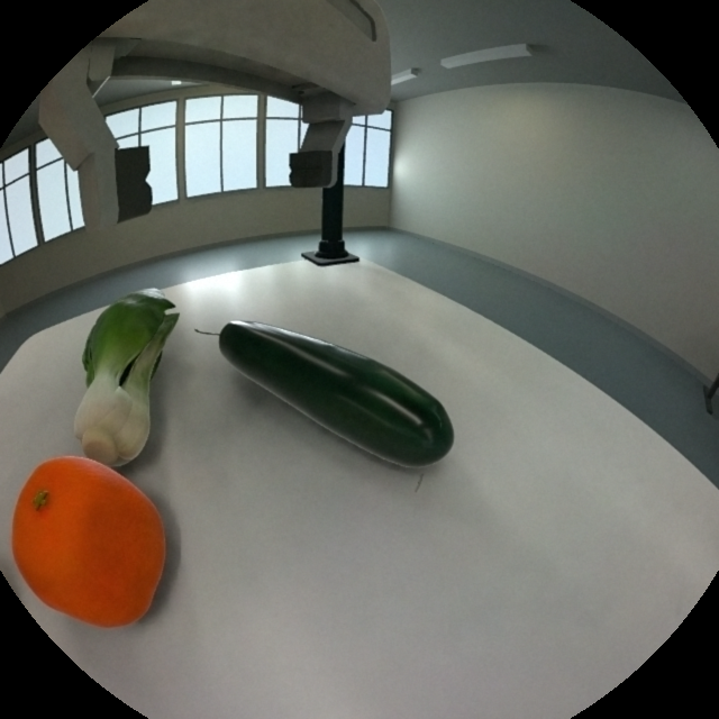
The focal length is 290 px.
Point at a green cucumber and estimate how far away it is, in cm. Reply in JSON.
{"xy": [311, 378], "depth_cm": 13.8}
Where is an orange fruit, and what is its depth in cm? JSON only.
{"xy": [106, 521], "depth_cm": 5.8}
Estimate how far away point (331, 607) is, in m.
0.078
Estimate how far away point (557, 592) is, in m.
0.073
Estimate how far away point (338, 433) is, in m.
0.135
